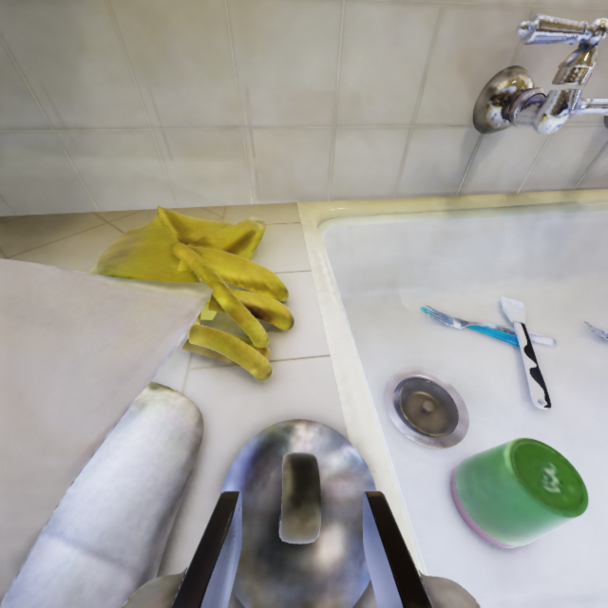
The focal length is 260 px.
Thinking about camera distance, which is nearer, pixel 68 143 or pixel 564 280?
pixel 68 143

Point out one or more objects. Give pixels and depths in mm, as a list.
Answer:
- fork (460,322): 457 mm
- yellow rubber gloves (193,247): 229 mm
- green cup (508,505): 219 mm
- faucet lever (583,33): 237 mm
- pastry brush (535,388): 355 mm
- sink drain strainer (421,408): 376 mm

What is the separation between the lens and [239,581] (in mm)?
107

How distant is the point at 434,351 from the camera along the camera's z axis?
16.64 inches

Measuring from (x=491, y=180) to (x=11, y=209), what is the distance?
0.718m

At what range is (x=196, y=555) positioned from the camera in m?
0.066

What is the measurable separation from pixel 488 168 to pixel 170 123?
0.463 metres

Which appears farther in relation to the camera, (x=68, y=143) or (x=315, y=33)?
(x=68, y=143)

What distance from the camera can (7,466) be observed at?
11.0 centimetres

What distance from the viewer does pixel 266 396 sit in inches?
6.91

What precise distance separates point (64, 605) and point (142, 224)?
0.357 m

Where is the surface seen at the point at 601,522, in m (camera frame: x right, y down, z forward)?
(0.311, 0.228, 0.268)

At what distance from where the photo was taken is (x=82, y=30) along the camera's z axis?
254mm

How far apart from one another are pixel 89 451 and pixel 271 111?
371 mm

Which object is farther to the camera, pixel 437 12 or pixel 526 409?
pixel 526 409

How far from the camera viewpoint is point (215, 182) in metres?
0.367

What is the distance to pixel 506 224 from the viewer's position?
0.447 m

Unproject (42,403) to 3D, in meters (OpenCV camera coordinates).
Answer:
(-0.135, 0.051, 0.132)
